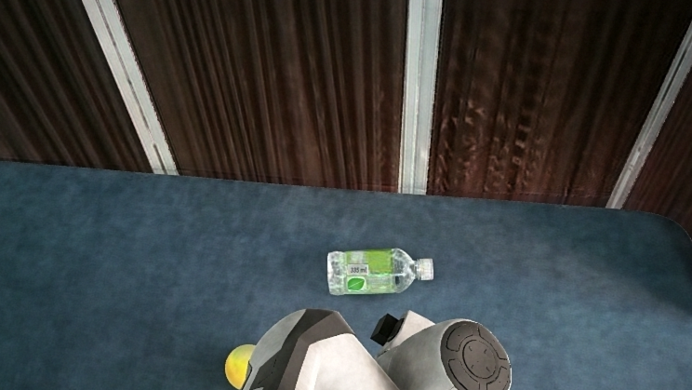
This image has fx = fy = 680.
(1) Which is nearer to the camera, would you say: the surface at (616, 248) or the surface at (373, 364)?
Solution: the surface at (373, 364)
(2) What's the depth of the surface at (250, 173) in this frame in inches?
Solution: 56.1 inches
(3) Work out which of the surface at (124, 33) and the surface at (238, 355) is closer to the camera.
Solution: the surface at (238, 355)
